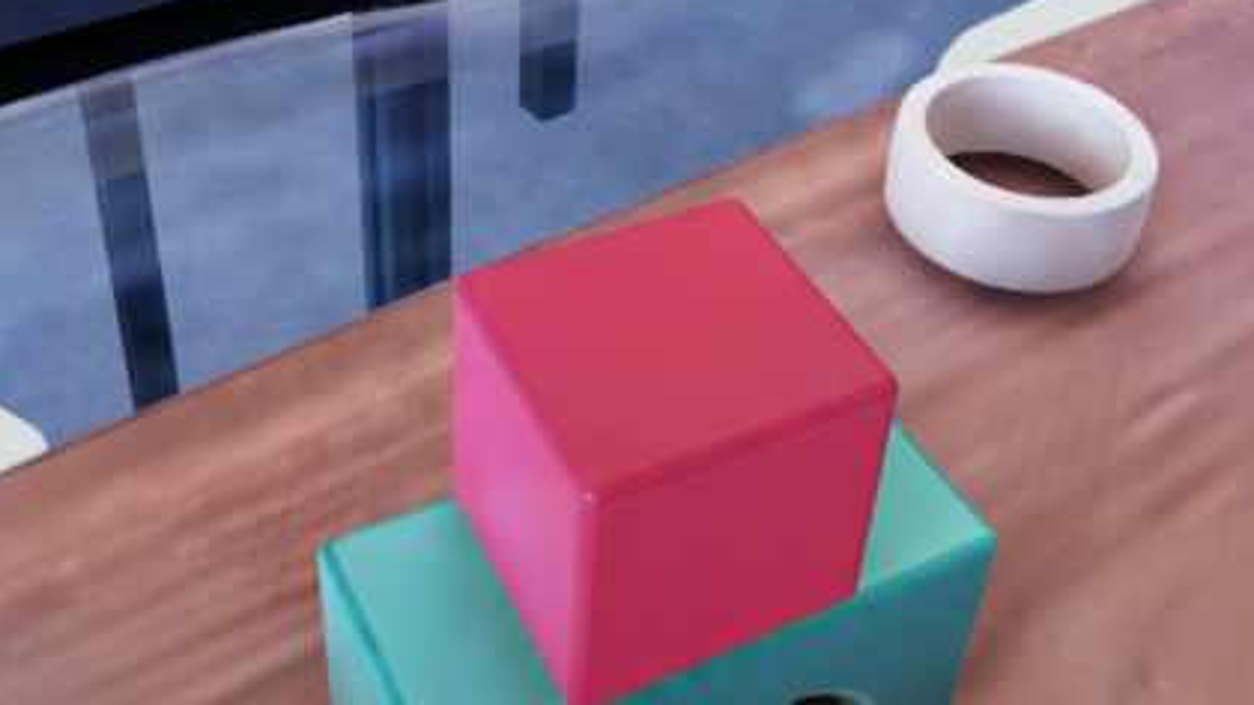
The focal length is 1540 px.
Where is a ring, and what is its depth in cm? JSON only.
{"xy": [1022, 106], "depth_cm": 25.9}
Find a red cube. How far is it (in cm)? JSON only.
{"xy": [667, 473], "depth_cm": 12.1}
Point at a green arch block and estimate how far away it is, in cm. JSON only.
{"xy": [467, 667], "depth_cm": 13.8}
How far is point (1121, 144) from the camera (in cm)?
24.7
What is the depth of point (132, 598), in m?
0.176
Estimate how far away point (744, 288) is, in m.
0.139
